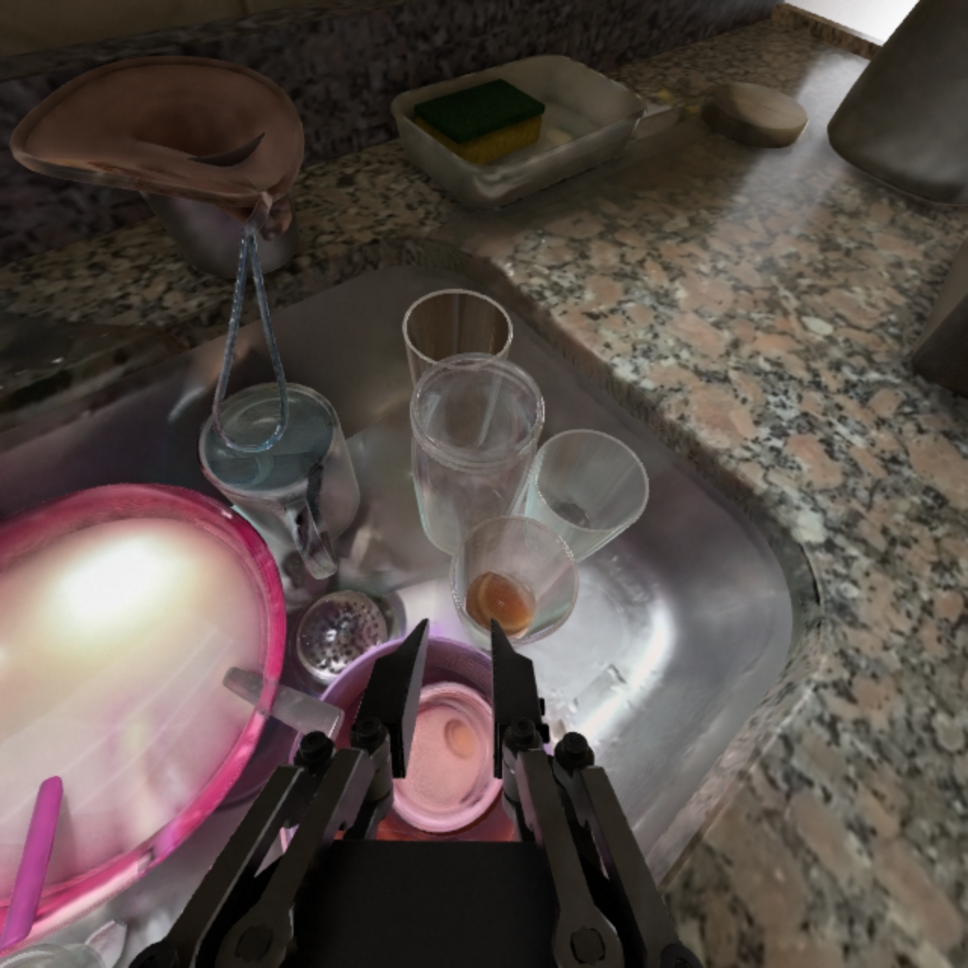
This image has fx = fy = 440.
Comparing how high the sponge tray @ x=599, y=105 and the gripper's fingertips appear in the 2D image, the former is higher.
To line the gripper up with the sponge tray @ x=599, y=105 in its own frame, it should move 103 millimeters right and 296 millimeters up.
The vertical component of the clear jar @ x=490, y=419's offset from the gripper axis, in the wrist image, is 65 millimeters up.
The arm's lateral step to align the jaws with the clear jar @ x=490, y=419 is 14 millimeters right.
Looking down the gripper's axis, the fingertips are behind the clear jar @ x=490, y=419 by 119 millimeters.
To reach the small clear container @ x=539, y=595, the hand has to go right.
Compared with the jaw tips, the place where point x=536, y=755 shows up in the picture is lower.
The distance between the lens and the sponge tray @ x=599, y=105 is 352 millimeters.
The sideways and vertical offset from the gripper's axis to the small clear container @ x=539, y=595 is 45 millimeters right and 43 millimeters down.
